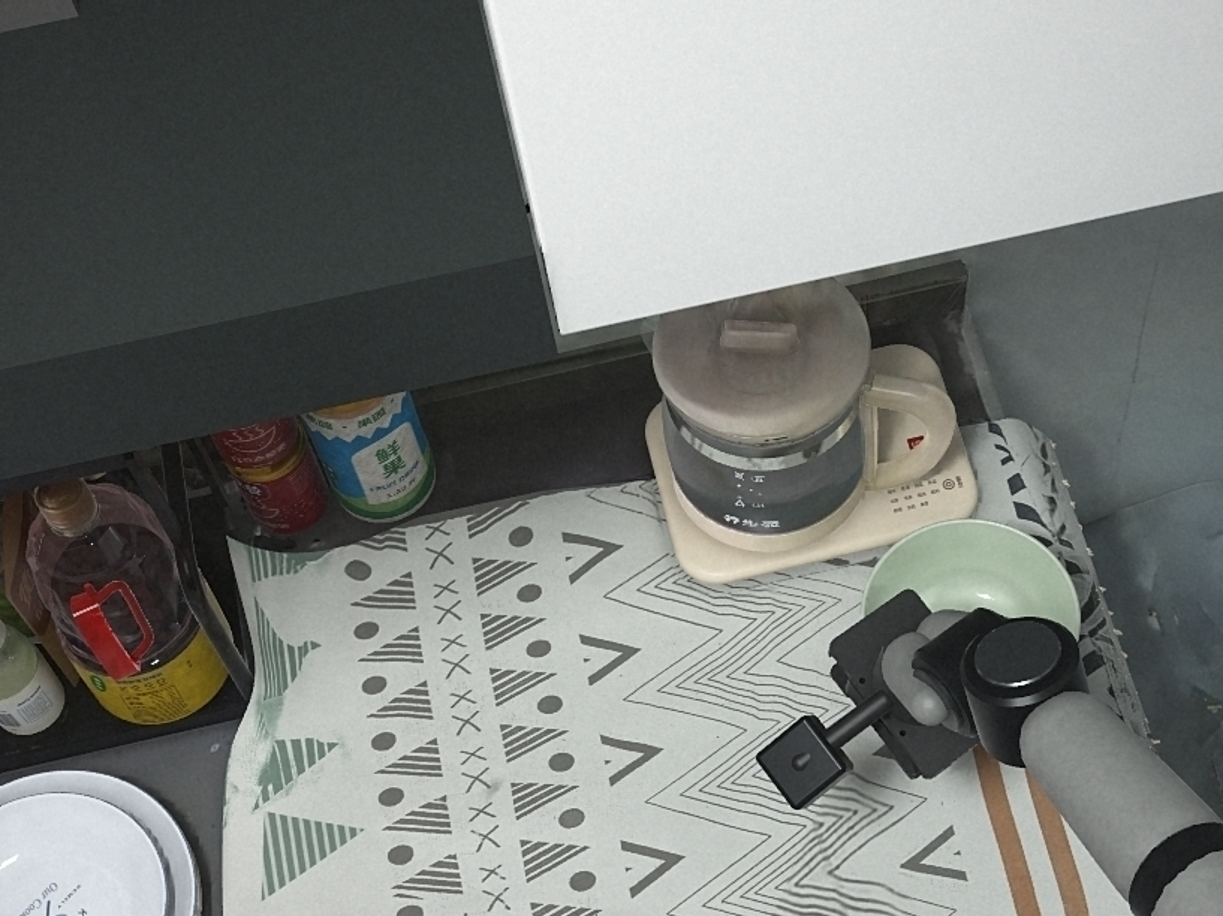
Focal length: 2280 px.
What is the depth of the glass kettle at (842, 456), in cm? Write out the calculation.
Actual size ~ 19.4 cm
Opposite edges: (673, 480), (950, 442)
Size in pixels = sqrt((950 - 673)**2 + (480 - 442)**2) = 280 px
Distance from the camera = focal length * actual size / size in pixels = 2280 * 19.4 / 280 = 158.0 cm
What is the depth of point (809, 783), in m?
1.34
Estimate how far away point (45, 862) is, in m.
1.54
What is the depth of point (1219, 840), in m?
1.08
